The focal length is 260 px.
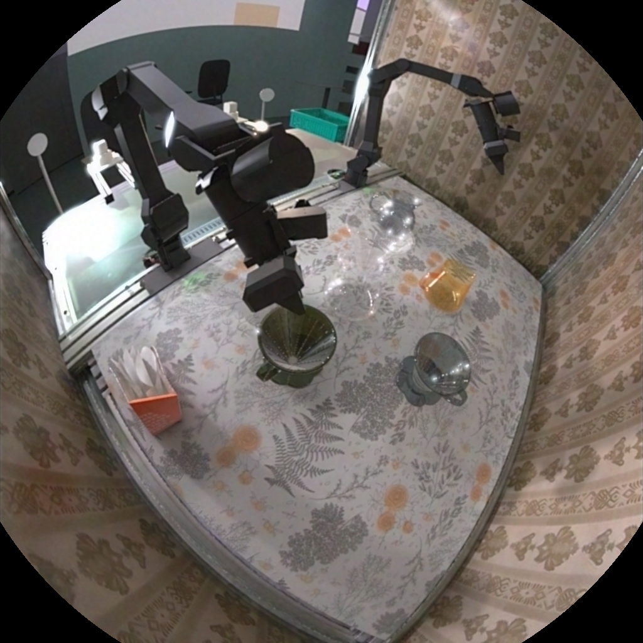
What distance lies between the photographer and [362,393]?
1.314ft

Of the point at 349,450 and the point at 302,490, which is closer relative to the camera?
the point at 302,490

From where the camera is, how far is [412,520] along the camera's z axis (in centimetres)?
29.7

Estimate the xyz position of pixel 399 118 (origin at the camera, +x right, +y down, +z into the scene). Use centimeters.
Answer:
(31.0, -80.3, 78.5)

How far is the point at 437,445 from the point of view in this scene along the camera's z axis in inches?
14.52

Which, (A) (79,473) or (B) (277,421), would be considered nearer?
(A) (79,473)

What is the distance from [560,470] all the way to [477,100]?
807mm

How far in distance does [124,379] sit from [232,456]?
0.670 ft

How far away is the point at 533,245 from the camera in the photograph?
2.373 ft

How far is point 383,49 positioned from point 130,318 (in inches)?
48.00

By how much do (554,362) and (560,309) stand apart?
0.24 meters

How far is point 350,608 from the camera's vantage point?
0.676 feet

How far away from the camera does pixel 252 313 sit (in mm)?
444

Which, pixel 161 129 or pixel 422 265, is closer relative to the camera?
pixel 422 265

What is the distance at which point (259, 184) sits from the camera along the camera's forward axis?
0.20 metres

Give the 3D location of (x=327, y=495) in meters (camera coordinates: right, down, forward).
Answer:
(0.008, 0.241, 0.307)

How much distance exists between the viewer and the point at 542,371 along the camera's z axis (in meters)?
0.50
